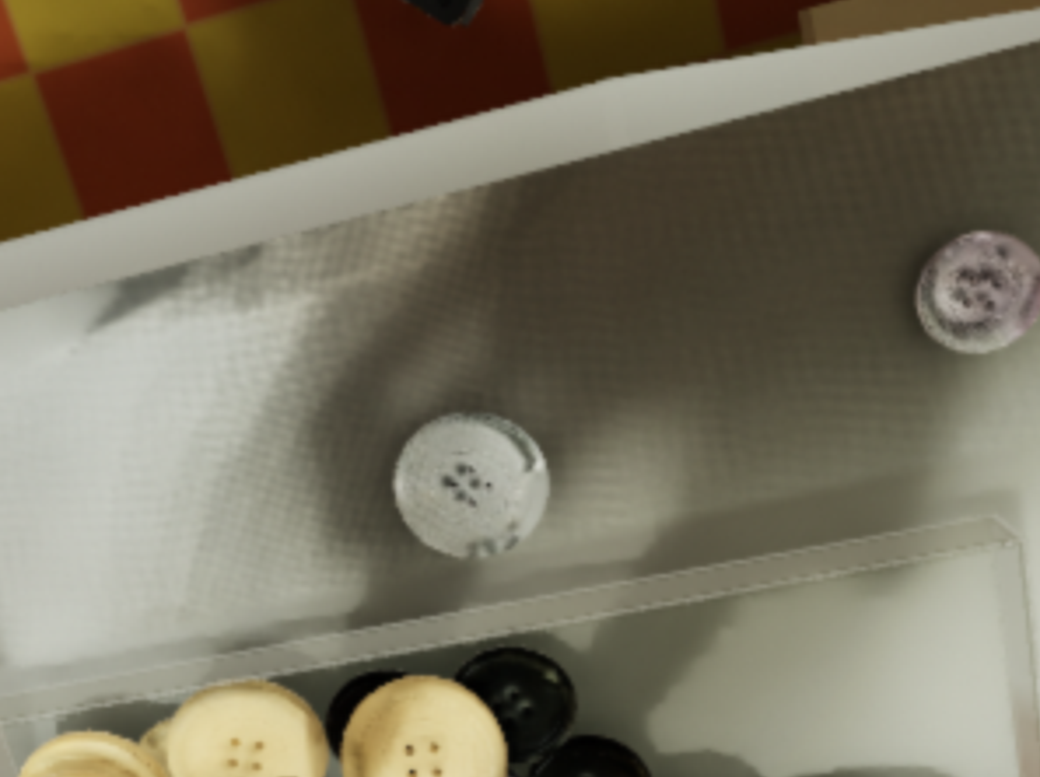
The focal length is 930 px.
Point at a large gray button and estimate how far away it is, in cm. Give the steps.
Position in the image: (446, 439)
Endpoints: (395, 484), (548, 484)
Span in pixels = 548 - 395 = 153 px
Actual span ≈ 2.7 cm
Depth = focal length · actual span / span in pixels = 930 · 2.7 / 153 = 16.4 cm
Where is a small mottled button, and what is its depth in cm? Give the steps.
Position in the image: (1024, 285)
Endpoints: (935, 337), (1027, 245)
Span in pixels = √((1027 - 935)² + (337 - 245)²) = 130 px
Actual span ≈ 2.0 cm
Depth = focal length · actual span / span in pixels = 930 · 2.0 / 130 = 14.3 cm
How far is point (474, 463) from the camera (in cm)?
16.0
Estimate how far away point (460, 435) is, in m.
0.159
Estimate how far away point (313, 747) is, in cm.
16.9
